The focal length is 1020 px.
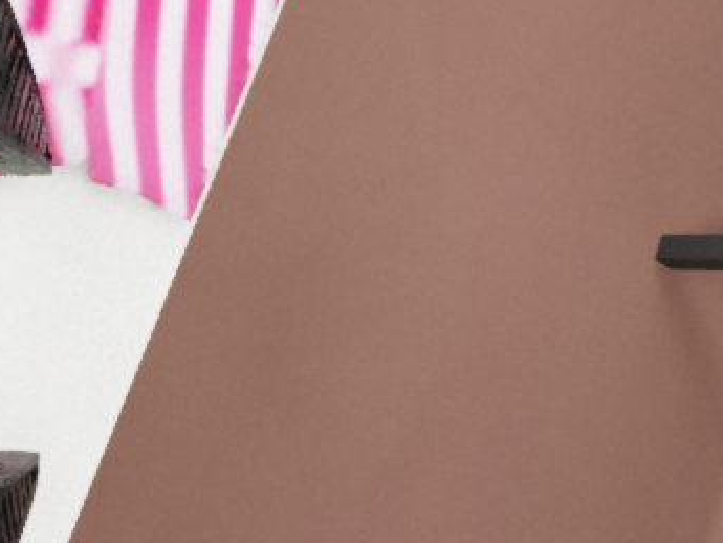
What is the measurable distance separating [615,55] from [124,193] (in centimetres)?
126.8

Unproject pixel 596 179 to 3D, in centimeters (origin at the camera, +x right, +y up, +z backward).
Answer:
(32.5, 12.8, -139.5)

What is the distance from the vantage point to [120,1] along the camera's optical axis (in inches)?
9.49

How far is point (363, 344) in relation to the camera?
118.3cm

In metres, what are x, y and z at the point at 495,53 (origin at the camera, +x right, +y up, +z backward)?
(0.171, 0.277, -1.288)

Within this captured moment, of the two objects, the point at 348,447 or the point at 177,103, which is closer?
the point at 177,103

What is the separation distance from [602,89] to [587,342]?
13.86 inches

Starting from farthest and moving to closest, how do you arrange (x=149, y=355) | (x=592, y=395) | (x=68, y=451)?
(x=592, y=395), (x=149, y=355), (x=68, y=451)

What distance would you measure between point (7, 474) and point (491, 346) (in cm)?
114.4

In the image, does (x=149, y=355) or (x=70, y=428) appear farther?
(x=149, y=355)

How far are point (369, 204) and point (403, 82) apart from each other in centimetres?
15.3

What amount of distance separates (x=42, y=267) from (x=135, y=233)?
0.023 meters

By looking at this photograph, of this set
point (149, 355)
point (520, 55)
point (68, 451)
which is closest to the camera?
point (68, 451)

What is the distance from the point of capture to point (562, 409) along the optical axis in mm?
1367

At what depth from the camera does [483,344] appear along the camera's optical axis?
4.217ft

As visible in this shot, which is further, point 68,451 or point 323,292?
point 323,292

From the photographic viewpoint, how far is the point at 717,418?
155.6 cm

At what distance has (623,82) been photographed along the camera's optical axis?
1.423 meters

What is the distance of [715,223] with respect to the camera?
5.070 feet

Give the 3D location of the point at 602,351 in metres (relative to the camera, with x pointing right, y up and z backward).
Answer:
(0.336, -0.111, -1.409)

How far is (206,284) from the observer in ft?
3.512

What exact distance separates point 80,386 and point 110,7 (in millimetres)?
89

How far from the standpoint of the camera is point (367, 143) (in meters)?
1.181
